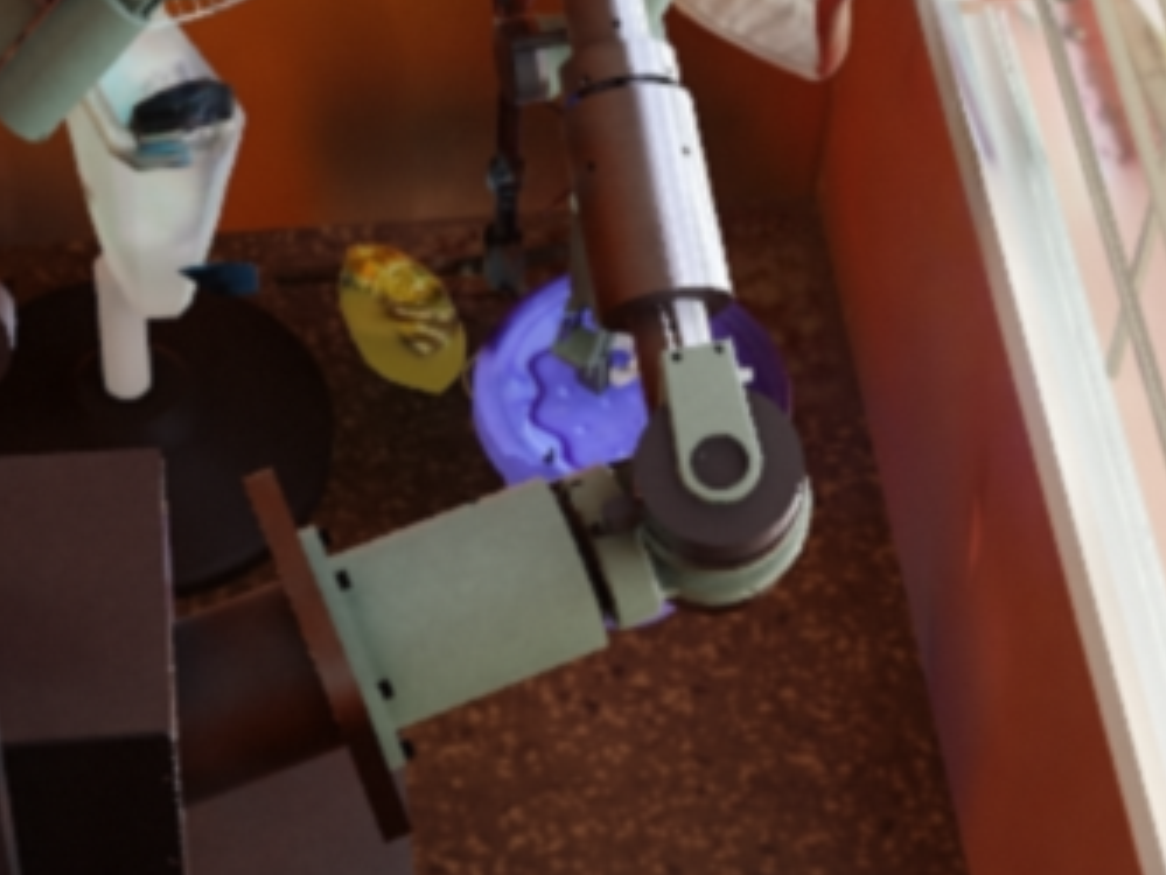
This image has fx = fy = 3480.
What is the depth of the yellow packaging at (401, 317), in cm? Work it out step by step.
Actual span ≈ 12.7 cm
Edges: (370, 245), (433, 391)
Span in the image = sqrt((433 - 370)^2 + (391 - 245)^2) = 159 px
Distance = focal length * actual span / span in the image = 3480 * 12.7 / 159 = 278.0 cm
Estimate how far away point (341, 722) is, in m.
1.659
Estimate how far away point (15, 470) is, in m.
1.680
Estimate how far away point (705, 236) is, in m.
1.870
